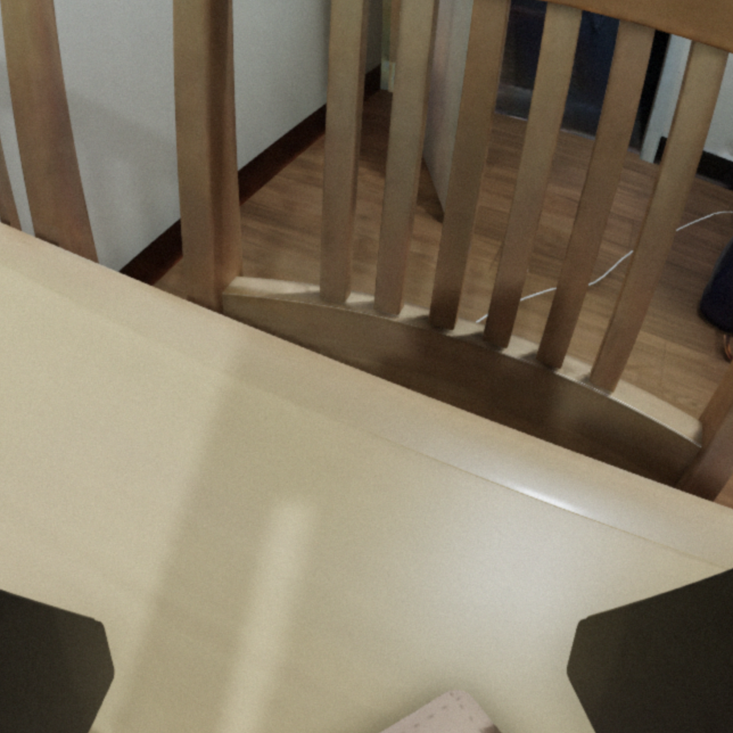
Distance, the chair @ [491, 370] to pixel [542, 694]?
About 0.373 metres.

Please report the distance between the lens and the chair @ [491, 370].
About 0.471 metres.

Find the real distance, not the image one, between pixel [247, 561] and pixel [178, 117].
About 0.365 metres.

What is the depth value of pixel [674, 429]?
About 0.408 metres.

Pixel [548, 640] closer than pixel [618, 68]? Answer yes or no.
Yes.

Compare the depth of pixel [326, 499] and pixel [542, 694]. Which is farther?
Pixel [326, 499].

